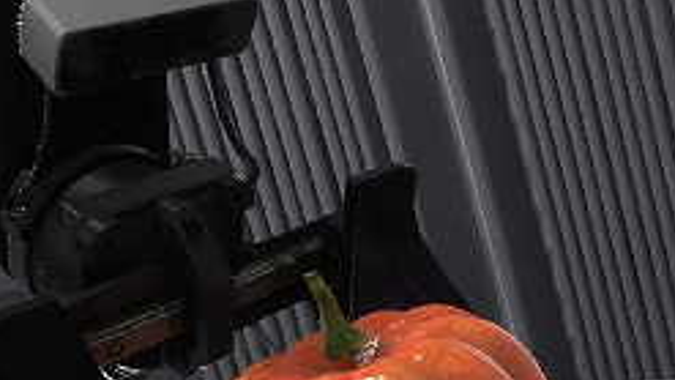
nearer the camera? the spot at (414,127) or the spot at (113,15)
spot at (113,15)
hey which is further back, the spot at (252,337) or the spot at (138,296)
spot at (252,337)
What depth does the camera see the spot at (515,239) at, in m? Roughly is fine. Just the number.
1.49
